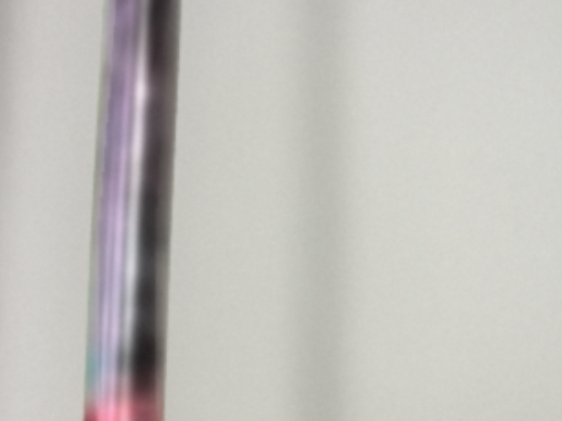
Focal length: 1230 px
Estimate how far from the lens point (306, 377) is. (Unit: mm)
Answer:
Relative to the camera, point (306, 377) sits at a depth of 177 mm.
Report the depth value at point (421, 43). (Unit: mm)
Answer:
The distance from the camera to point (421, 43) comes out to 189 mm.
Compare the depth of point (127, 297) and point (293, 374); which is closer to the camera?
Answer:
Looking at point (127, 297) and point (293, 374), what sits nearer the lens is point (127, 297).
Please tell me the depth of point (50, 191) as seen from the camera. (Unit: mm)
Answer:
From where the picture was taken, point (50, 191) is about 179 mm away.
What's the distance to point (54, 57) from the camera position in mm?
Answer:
Relative to the camera, point (54, 57) sits at a depth of 183 mm.
